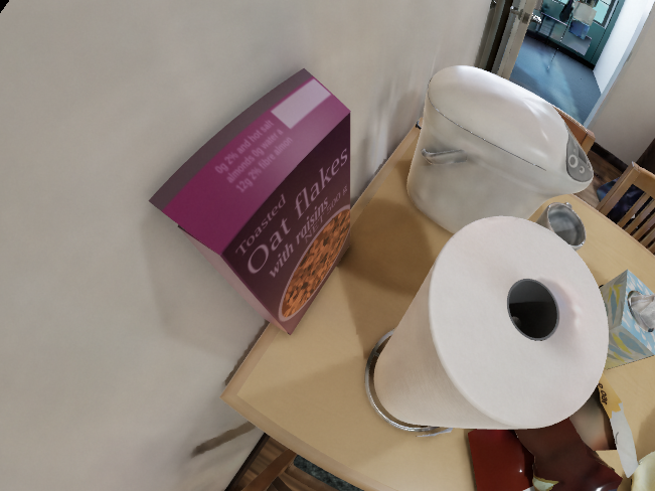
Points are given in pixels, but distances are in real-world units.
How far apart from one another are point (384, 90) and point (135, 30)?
436mm

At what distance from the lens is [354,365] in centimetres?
40.4

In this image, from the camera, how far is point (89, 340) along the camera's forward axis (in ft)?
0.575

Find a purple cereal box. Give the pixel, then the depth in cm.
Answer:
(282,214), 25.1 cm

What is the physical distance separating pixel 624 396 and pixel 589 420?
25.2 centimetres

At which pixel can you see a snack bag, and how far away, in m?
[562,485], 0.194 m

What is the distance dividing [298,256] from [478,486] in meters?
0.416

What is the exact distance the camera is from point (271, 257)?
0.267 m

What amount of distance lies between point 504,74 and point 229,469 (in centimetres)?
207.7

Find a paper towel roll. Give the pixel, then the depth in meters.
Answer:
(561, 314), 0.139 meters

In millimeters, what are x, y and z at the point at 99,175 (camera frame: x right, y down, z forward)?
(-144, -45, 144)

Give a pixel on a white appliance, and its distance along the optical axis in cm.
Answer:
(464,163), 37.1 cm

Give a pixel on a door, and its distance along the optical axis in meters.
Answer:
(521,22), 0.874 meters

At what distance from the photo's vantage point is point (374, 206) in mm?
541

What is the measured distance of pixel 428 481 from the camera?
0.306 m

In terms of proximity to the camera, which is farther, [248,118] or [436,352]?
[248,118]

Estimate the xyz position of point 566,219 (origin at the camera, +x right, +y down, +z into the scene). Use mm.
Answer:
(443, -54, 418)

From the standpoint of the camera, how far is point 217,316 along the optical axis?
0.348 metres

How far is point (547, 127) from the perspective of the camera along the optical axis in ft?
0.947

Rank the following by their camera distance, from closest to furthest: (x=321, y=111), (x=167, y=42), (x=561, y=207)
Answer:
(x=167, y=42), (x=321, y=111), (x=561, y=207)

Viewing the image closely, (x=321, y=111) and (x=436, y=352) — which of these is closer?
(x=436, y=352)

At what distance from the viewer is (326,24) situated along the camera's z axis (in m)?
0.250
